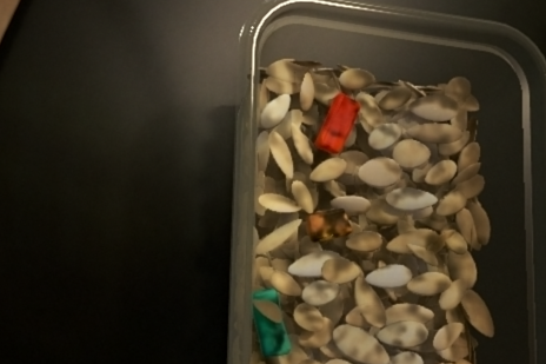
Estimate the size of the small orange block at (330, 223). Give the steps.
True size ≈ 1.8 cm
Edges: (306, 229), (348, 220)
Size in the image = √((348 − 306)² + (229 − 220)²) = 43 px
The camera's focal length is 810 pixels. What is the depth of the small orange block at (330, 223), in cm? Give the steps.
Depth = focal length × true size / size in the image = 810 × 1.8 / 43 = 33.9 cm
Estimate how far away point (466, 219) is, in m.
0.350
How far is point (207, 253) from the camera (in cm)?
36.1
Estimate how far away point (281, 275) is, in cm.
32.4
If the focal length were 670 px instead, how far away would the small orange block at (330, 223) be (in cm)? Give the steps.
Depth = focal length × true size / size in the image = 670 × 1.8 / 43 = 28.0 cm
